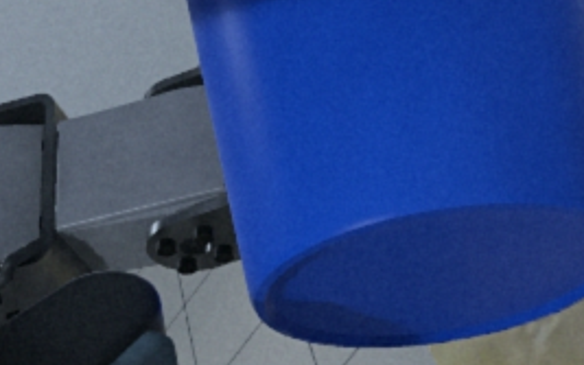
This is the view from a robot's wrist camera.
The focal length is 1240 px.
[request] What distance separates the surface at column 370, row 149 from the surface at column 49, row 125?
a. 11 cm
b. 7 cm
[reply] a
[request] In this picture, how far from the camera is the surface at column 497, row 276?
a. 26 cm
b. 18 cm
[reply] b
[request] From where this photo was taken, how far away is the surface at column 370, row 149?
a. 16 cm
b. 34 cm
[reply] a
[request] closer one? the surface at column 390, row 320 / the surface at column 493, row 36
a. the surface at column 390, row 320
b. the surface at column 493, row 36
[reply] b
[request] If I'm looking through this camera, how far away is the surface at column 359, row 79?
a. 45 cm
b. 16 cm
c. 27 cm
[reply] b
